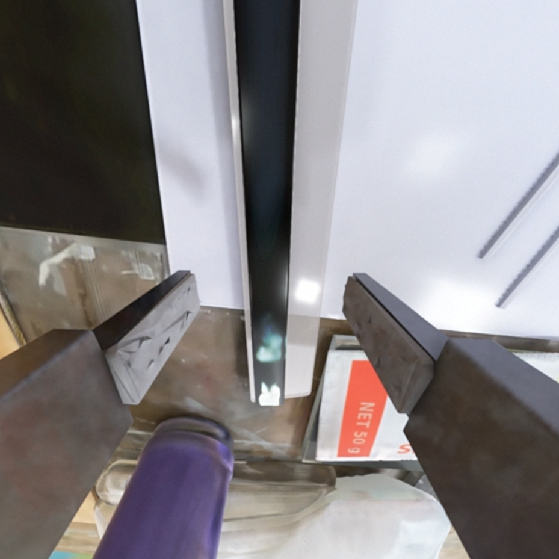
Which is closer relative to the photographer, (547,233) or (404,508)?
(547,233)

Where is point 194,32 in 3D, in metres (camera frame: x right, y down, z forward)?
(-0.040, -0.113, 0.087)

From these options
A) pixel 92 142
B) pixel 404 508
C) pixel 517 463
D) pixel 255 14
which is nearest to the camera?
pixel 517 463

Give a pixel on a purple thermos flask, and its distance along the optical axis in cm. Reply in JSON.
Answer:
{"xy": [174, 487], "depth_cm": 15.4}

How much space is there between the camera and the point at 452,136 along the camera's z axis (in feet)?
0.359

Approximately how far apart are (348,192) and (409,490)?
1.009 ft

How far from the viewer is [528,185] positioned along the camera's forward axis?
0.121m

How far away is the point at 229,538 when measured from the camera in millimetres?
195

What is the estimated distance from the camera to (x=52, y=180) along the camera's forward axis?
109 millimetres

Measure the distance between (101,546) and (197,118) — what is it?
0.291 metres

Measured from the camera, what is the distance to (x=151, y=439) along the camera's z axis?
18.8cm

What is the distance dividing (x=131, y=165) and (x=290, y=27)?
0.102 m

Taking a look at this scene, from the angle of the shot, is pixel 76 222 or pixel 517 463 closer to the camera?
pixel 517 463

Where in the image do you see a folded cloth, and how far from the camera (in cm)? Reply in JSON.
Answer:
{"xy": [276, 494], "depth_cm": 21.5}

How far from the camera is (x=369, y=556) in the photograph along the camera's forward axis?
19.8 centimetres

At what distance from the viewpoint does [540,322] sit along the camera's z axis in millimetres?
162

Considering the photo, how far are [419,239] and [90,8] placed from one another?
205mm

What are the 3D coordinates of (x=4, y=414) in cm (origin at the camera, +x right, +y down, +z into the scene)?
(-3.2, 1.6, 2.0)

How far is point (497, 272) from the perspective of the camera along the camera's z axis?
0.143 m

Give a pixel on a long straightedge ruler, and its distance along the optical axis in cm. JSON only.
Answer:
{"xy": [284, 129], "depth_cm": 9.2}
